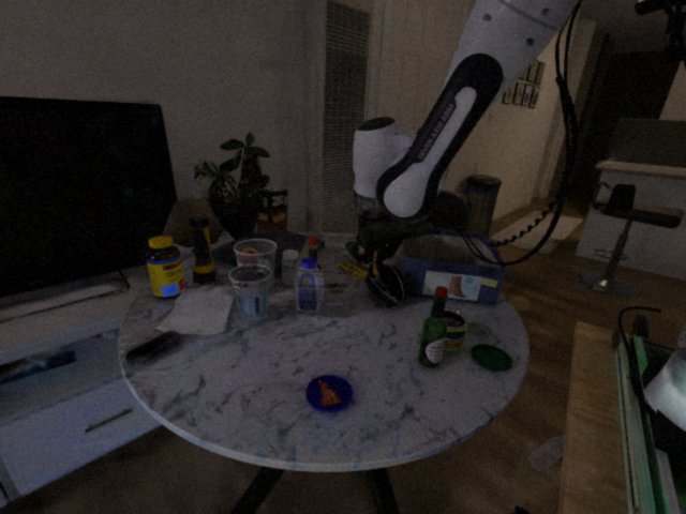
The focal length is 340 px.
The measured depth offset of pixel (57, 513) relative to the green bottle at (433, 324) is 40.5 cm.
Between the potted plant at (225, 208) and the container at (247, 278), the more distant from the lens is the potted plant.
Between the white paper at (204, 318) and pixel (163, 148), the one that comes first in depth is the white paper at (204, 318).
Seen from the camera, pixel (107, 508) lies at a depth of 110.8 cm.
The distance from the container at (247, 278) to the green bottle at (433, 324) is 42.0 cm.
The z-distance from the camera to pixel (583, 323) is 80.0 cm.
